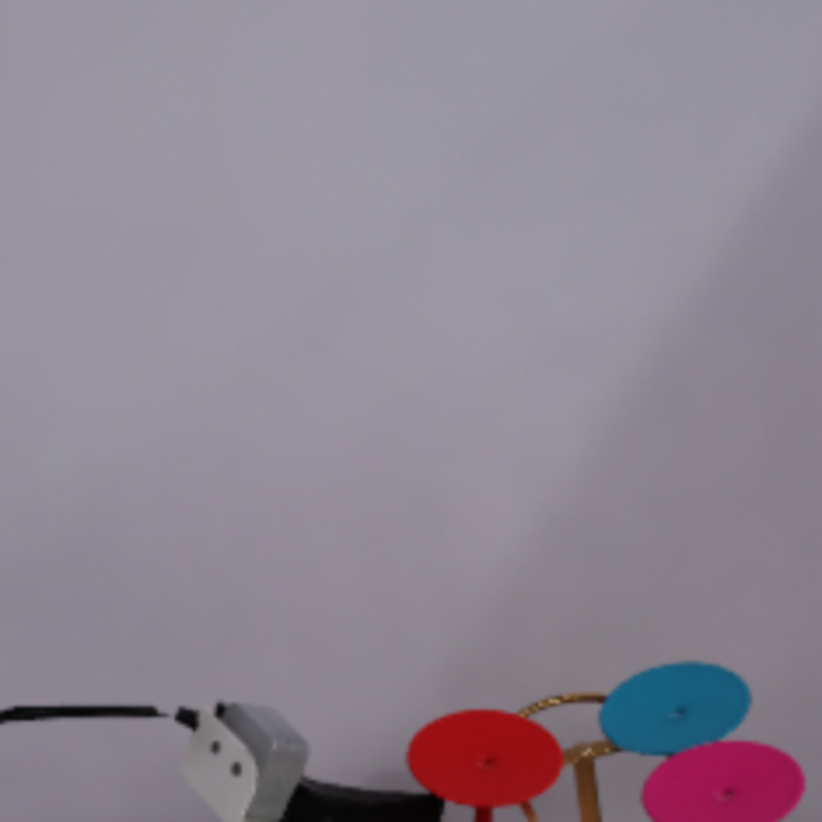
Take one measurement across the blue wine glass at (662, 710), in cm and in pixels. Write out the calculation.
Physical size: about 7.5 cm
Endpoints: (602, 729), (745, 685)
Size in the image = sqrt((745 - 602)^2 + (729 - 685)^2) = 150 px
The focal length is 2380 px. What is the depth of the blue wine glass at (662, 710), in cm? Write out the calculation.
Distance = focal length * physical size / size in the image = 2380 * 7.5 / 150 = 119.0 cm
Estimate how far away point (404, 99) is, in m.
1.331
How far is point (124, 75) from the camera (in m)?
1.279
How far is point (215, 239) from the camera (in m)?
1.325
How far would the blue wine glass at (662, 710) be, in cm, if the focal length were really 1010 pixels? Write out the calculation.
Distance = focal length * physical size / size in the image = 1010 * 7.5 / 150 = 50.5 cm
